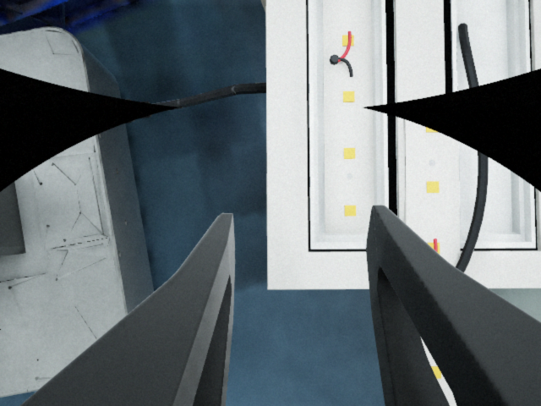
### Is the point at (363, 193) out past 28 cm from the camera?
no

### Depth to the point at (389, 178), please.
Approximately 19.0 cm.

### How far is it from the point at (389, 178) over to the point at (259, 5)?
I get 93.0 cm.

### Roughly how far is the point at (327, 396) from the point at (251, 356) in the actual scene?
Roughly 15.3 cm in a straight line.

### please estimate depth for the point at (259, 5)
Looks like 104.6 cm.

